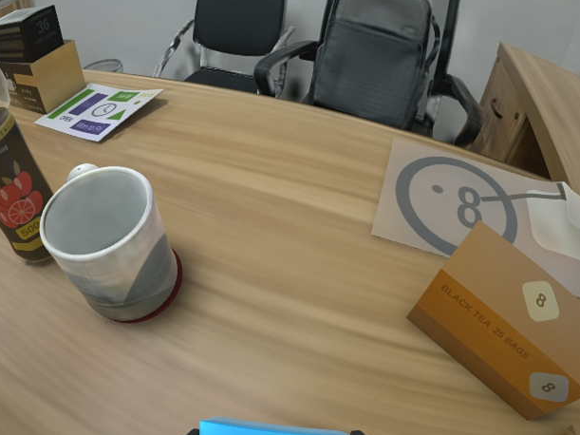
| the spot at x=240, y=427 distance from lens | 90 millimetres |
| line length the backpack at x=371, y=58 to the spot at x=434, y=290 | 870 millimetres |
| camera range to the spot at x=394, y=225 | 349 millimetres |
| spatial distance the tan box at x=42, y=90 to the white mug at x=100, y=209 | 354 millimetres |
